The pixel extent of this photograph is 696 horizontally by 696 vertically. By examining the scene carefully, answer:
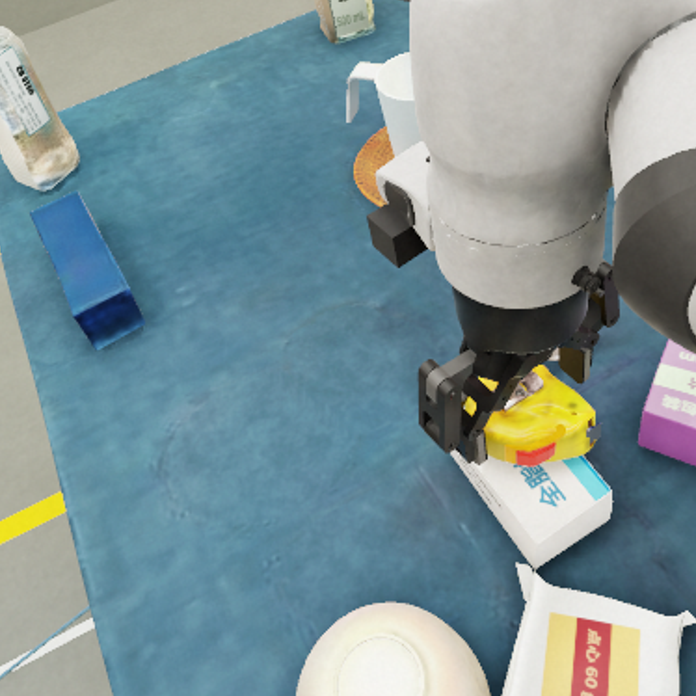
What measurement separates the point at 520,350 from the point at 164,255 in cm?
45.5

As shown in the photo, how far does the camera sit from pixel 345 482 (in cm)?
61.6

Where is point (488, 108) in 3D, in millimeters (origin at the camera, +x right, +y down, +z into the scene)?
(55, -94, 307)

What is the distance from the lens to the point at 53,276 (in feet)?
2.633

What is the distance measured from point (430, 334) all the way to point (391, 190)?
255 mm

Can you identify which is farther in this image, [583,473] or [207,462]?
[207,462]

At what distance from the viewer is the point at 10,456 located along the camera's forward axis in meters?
1.592

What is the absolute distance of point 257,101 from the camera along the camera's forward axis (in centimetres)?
92.5

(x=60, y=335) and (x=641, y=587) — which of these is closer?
(x=641, y=587)

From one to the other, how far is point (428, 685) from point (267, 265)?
40.5 centimetres

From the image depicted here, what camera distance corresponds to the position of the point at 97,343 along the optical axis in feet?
2.388

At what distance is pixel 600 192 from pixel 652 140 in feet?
0.291

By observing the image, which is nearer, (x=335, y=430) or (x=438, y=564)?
(x=438, y=564)

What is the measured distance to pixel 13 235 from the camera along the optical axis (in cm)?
85.0

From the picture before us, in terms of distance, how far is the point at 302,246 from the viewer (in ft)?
2.522

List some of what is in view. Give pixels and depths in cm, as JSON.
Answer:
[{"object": "dark blue box", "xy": [95, 270], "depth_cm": 72.2}, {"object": "white packaged snack", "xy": [624, 678], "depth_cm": 48.5}, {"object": "clear bottle", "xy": [30, 114], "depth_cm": 81.4}]

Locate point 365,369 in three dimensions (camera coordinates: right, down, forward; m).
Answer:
(0.015, 0.015, 0.672)

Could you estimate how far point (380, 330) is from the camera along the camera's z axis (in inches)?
27.29
